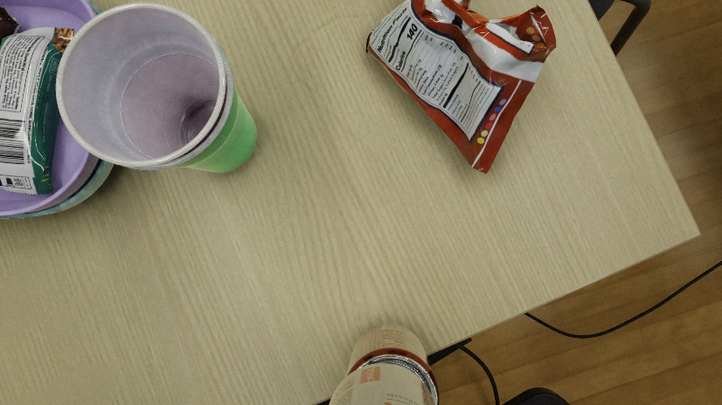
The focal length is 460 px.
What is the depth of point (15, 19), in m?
0.351
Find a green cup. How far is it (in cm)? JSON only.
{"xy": [239, 124], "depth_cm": 30.8}
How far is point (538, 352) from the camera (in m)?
1.066
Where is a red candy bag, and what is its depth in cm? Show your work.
Pixel: (426, 36)
Opposite edges: (422, 107), (527, 10)
Span in pixels = √((527 − 422)² + (107 − 10)²) = 143 px
Actual span ≈ 9.9 cm
Distance = focal length × actual span ÷ span in pixels = 460 × 9.9 ÷ 143 = 31.8 cm
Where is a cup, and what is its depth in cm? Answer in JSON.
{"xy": [144, 88], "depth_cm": 31.1}
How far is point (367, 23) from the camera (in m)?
0.389
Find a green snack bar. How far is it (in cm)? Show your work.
Pixel: (14, 168)
Opposite edges: (13, 191), (35, 28)
Span in pixels = √((35 − 13)² + (191 − 28)²) = 164 px
Actual span ≈ 12.6 cm
Distance = focal length × actual span ÷ span in pixels = 460 × 12.6 ÷ 164 = 35.3 cm
